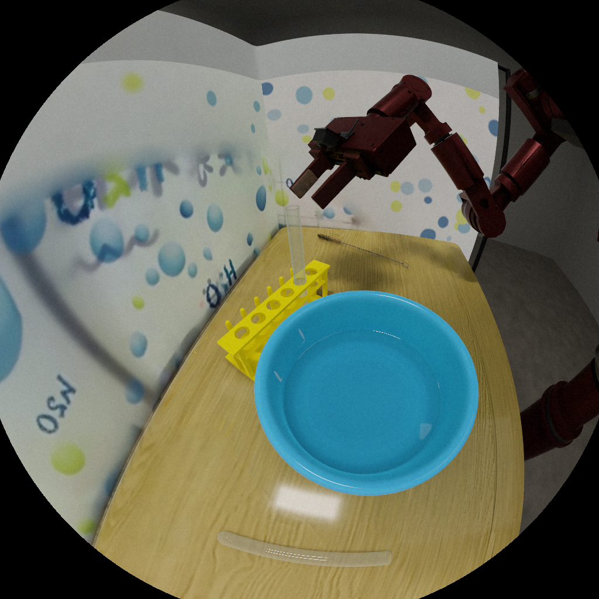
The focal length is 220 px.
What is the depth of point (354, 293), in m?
0.319
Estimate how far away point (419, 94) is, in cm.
21.2
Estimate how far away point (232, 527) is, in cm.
15.7
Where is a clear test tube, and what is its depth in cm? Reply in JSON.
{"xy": [241, 540], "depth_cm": 13.6}
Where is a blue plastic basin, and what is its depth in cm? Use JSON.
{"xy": [319, 387], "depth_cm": 28.6}
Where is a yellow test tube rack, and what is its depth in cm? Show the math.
Position in the image: (252, 343)
Endpoints: (230, 362), (317, 260)
Span in the image = sqrt((317 - 230)^2 + (362 - 260)^2) = 134 px
Actual span: about 22.5 cm
Distance = focal length * actual span / span in the image = 220 * 22.5 / 134 = 36.9 cm
